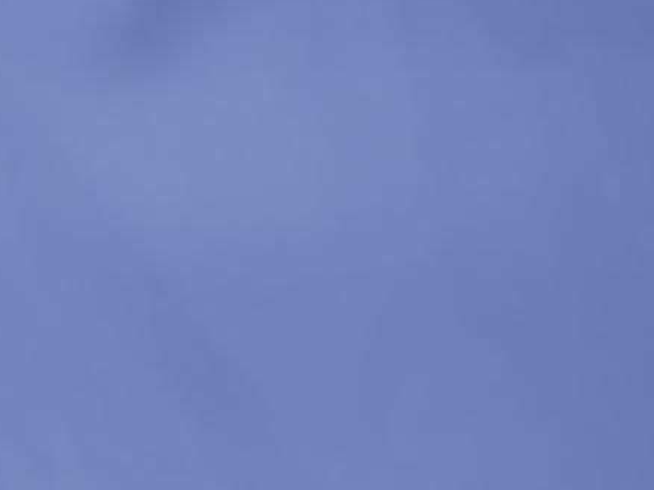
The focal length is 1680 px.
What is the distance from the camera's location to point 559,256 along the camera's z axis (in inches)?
13.51

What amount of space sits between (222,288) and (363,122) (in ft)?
0.156

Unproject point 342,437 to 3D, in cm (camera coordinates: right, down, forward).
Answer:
(0.3, 3.7, 32.9)

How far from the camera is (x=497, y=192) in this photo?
0.349m

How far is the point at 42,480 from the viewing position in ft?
1.047

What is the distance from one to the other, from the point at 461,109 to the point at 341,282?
4.7 centimetres

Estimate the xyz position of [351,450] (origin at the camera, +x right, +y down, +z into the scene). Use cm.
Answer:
(0.5, 4.0, 32.8)

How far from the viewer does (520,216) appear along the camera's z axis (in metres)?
0.347

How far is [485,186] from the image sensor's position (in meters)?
0.349

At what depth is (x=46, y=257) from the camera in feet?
1.112

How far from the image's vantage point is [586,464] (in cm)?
32.7

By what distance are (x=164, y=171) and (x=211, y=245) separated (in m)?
0.020

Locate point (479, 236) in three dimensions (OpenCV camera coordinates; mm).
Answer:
(31, -2, 345)

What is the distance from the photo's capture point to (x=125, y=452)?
0.322m

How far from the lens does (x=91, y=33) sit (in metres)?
0.358
